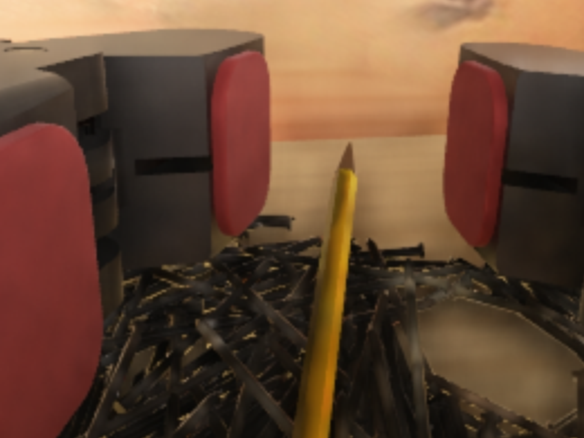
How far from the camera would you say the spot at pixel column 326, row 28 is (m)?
around 0.20 m

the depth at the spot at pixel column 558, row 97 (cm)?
around 12 cm

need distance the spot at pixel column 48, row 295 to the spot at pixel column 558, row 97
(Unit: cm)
around 8 cm

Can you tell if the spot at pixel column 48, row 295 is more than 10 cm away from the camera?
no

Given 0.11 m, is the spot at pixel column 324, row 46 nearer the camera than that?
no

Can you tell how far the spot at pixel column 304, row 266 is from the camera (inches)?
around 7 in

